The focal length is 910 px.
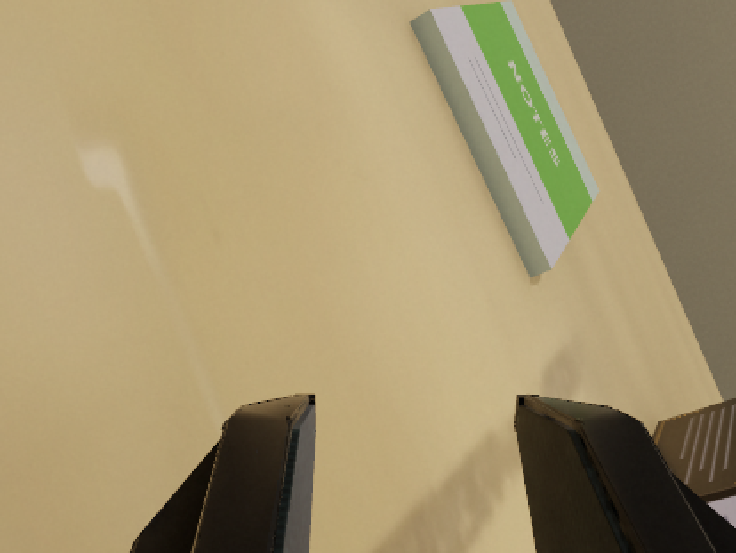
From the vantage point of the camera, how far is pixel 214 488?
3.43 inches

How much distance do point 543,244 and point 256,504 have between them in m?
0.423

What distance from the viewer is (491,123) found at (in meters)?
0.496

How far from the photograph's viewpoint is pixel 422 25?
0.481m

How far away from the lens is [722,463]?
0.489 m

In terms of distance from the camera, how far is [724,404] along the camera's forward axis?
1.958ft

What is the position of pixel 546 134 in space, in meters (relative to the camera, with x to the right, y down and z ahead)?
(0.116, -0.092, 0.602)

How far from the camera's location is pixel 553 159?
0.593m

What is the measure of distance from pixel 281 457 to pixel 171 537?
1.4 centimetres

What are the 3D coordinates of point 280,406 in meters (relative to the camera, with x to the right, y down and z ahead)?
(-0.011, 0.016, 0.114)

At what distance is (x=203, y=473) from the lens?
3.98 inches

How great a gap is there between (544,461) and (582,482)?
1.7cm

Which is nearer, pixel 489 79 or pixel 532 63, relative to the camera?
pixel 489 79

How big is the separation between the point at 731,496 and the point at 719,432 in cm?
9.8

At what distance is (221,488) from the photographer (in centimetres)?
8.7
